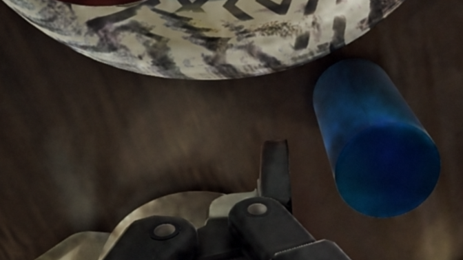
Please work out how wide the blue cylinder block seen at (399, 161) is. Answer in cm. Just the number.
2.9
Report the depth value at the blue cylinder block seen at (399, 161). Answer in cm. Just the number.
16.0
